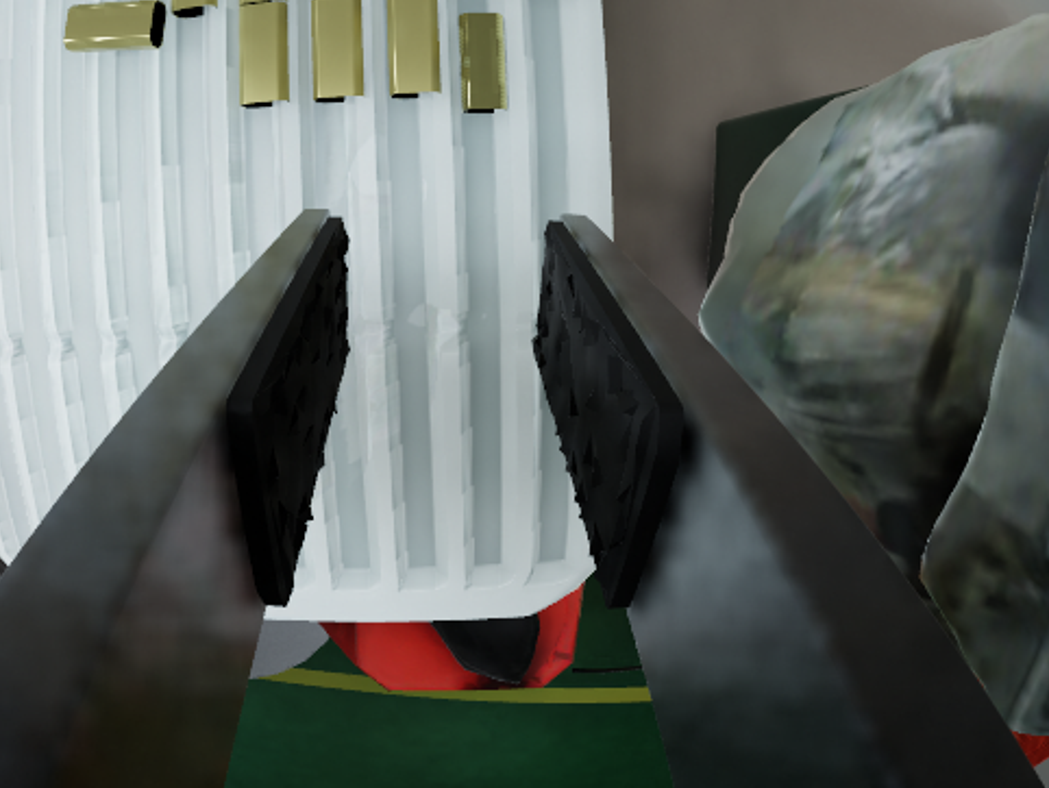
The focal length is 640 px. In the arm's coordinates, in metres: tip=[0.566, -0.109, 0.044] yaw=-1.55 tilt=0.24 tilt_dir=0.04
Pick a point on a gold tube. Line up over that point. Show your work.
Gold tube: pixel (260, 90)
Where the gripper would land: (437, 236)
Gap right in the image ≈ -0.067 m
Gap up in the image ≈ 0.054 m
Image right, in the arm's axes = (cos(yaw), sin(yaw)) = (cos(-1.55), sin(-1.55)) = (0.021, -1.000)
Image up, in the arm's axes = (-sin(yaw), cos(yaw)) = (1.000, 0.021)
Move = gap right × image right + gap up × image up = -0.067 × (0.021, -1.000) + 0.054 × (1.000, 0.021) = (0.053, 0.068) m
Target = tip + move = (0.566, -0.109) + (0.053, 0.068) = (0.619, -0.041) m
Length of the move = √(0.053² + 0.068²) = 0.086 m
Already lined up (within 0.02 m)? 0.086 ≥ 0.02, so no
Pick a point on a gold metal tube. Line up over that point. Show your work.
Gold metal tube: pixel (486, 85)
Where the gripper would land: (437, 236)
Gap right in the image ≈ 0.016 m
Gap up in the image ≈ 0.057 m
Image right, in the arm's axes = (cos(yaw), sin(yaw)) = (cos(-1.55), sin(-1.55)) = (0.021, -1.000)
Image up, in the arm's axes = (-sin(yaw), cos(yaw)) = (1.000, 0.021)
Move = gap right × image right + gap up × image up = 0.016 × (0.021, -1.000) + 0.057 × (1.000, 0.021) = (0.057, -0.015) m
Target = tip + move = (0.566, -0.109) + (0.057, -0.015) = (0.623, -0.124) m
Length of the move = √(0.057² + (-0.015)²) = 0.059 m
Already lined up (within 0.02 m)? 0.059 ≥ 0.02, so no
